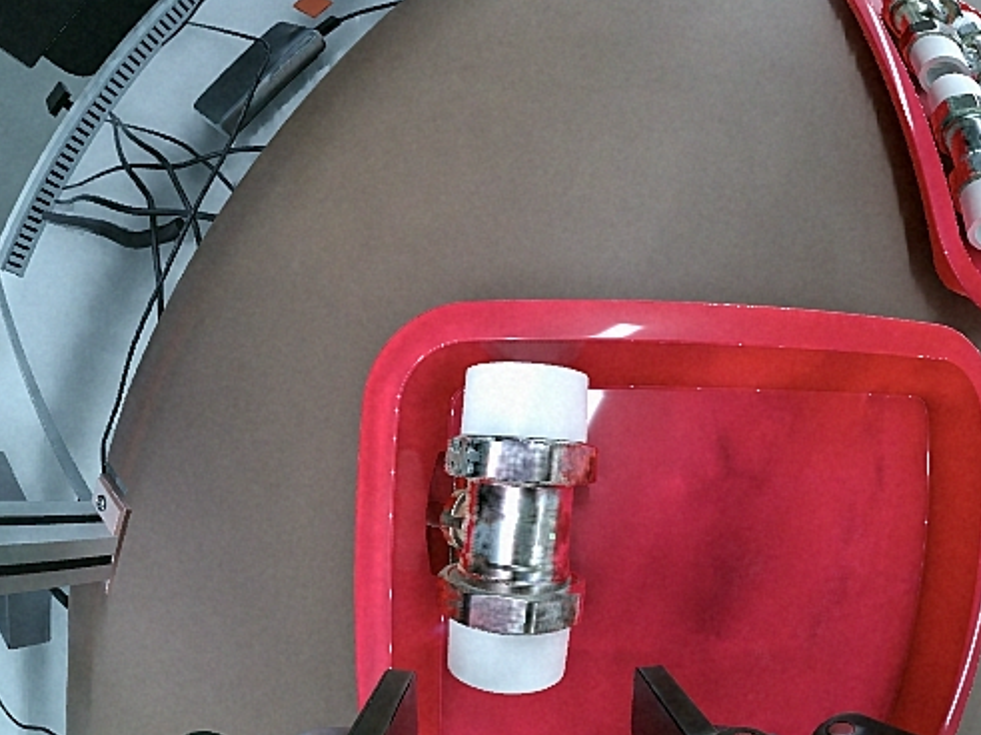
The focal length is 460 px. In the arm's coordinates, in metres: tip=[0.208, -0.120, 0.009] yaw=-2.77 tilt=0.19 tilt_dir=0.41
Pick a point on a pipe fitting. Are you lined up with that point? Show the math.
Pipe fitting: at (528, 406)
Spot straight below the gripper: (541, 666)
Error right in the picture ≈ -0.003 m
Error up in the picture ≈ 0.080 m
Picture right, in the arm's axes = (cos(yaw), sin(yaw)) = (cos(-2.77), sin(-2.77)) = (-0.932, -0.363)
Picture up, in the arm's axes = (-sin(yaw), cos(yaw)) = (0.363, -0.932)
Move = error right × picture right + error up × picture up = -0.003 × (-0.932, -0.363) + 0.080 × (0.363, -0.932) = (0.032, -0.073) m
Target = tip + move = (0.208, -0.120) + (0.032, -0.073) = (0.240, -0.193) m
Distance to move = √(0.032² + (-0.073)²) = 0.080 m
Lined up (within 0.02 m)? 0.080 ≥ 0.02, so no
